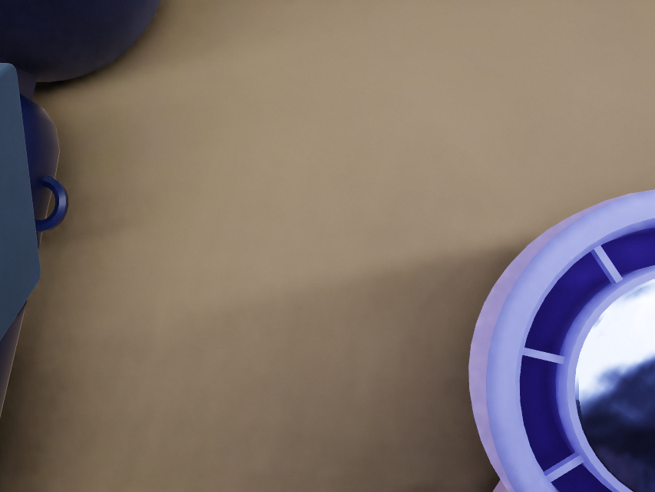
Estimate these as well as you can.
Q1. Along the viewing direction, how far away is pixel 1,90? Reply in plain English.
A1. Pixel 1,90 sits 7.6 centimetres from the camera.

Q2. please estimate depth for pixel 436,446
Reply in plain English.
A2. The range from the camera to pixel 436,446 is 17.2 centimetres.

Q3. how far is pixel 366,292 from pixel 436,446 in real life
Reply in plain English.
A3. The distance from pixel 436,446 to pixel 366,292 is 3.2 centimetres.

